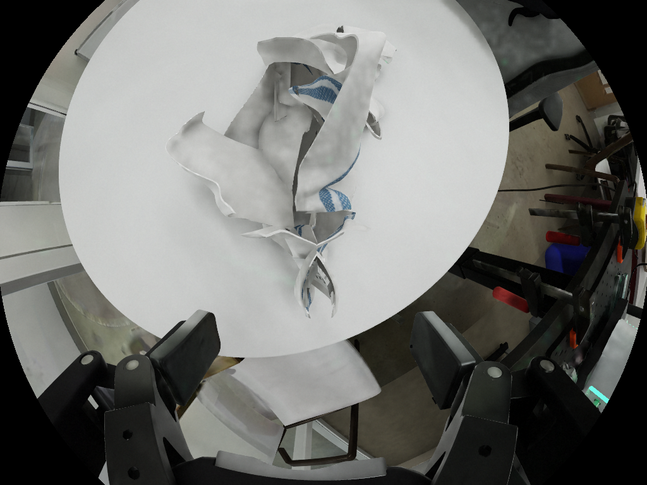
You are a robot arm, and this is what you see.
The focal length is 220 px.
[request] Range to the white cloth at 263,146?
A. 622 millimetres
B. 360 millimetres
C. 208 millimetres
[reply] C. 208 millimetres
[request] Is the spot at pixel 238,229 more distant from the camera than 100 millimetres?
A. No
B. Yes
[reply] B. Yes
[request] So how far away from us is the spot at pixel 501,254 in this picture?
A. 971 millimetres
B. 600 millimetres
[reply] A. 971 millimetres
